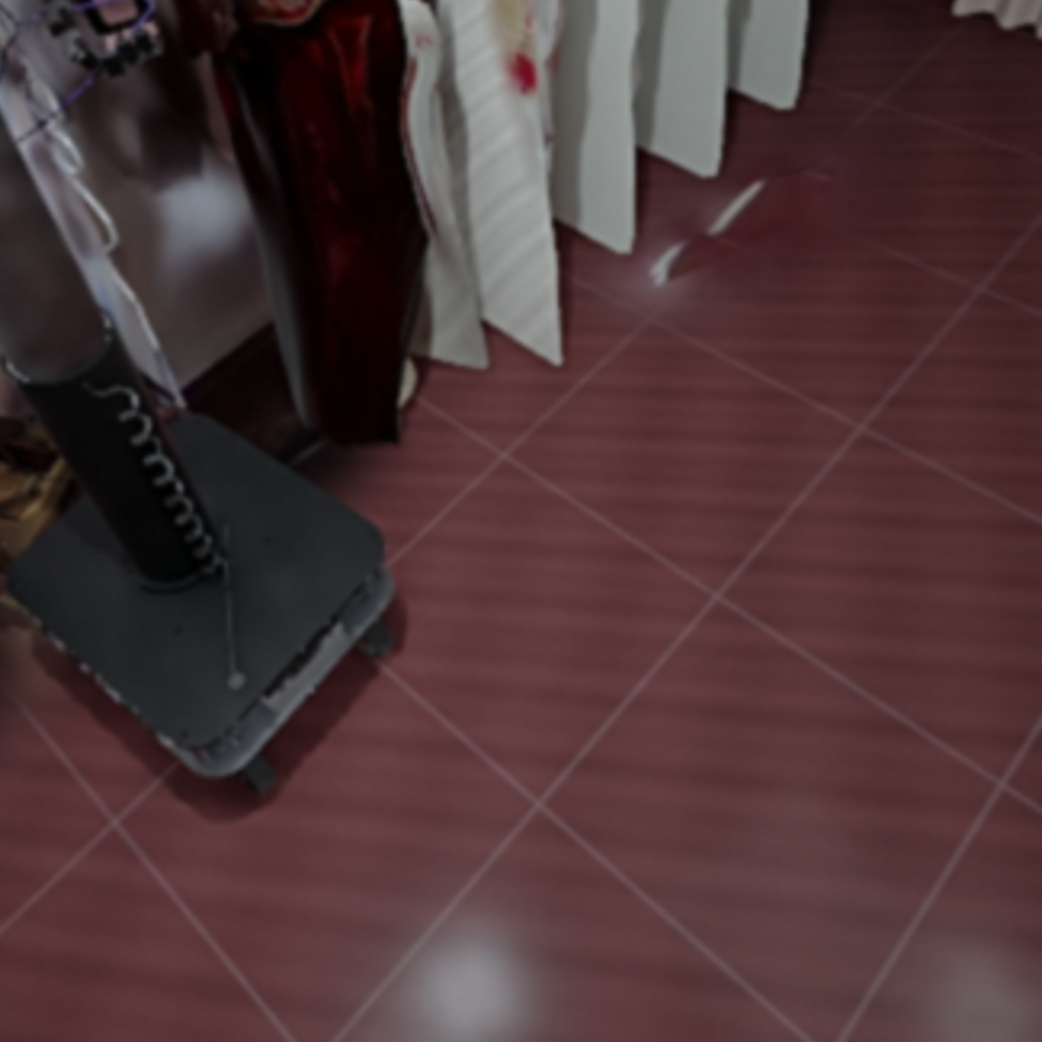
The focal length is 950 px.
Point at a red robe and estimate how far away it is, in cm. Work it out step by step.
Pixel: (335, 94)
Opposite edges: (211, 79), (438, 5)
Span in pixels = √((438 - 211)² + (79 - 5)²) = 239 px
Actual span ≈ 46.4 cm
Depth = focal length × actual span / span in pixels = 950 × 46.4 / 239 = 184.4 cm
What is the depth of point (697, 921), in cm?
167.3
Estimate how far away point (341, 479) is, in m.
2.356
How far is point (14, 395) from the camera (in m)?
2.465
